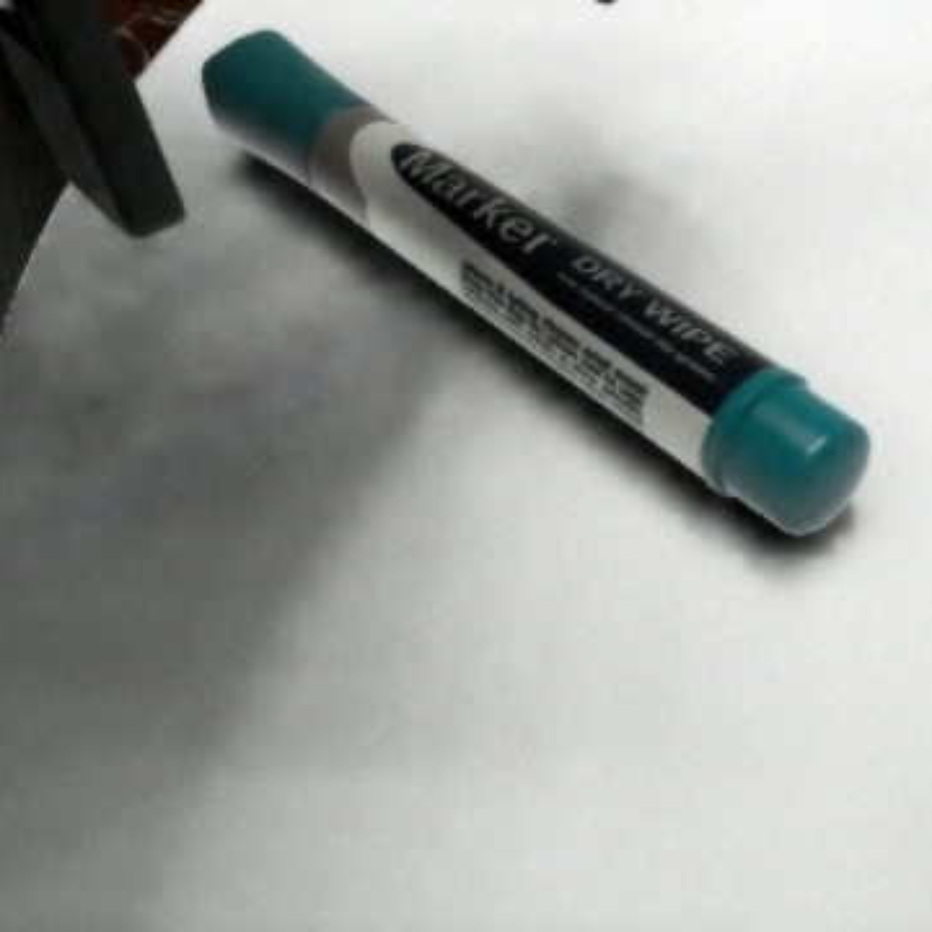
* **width across the teal marker:** 1.5 centimetres.
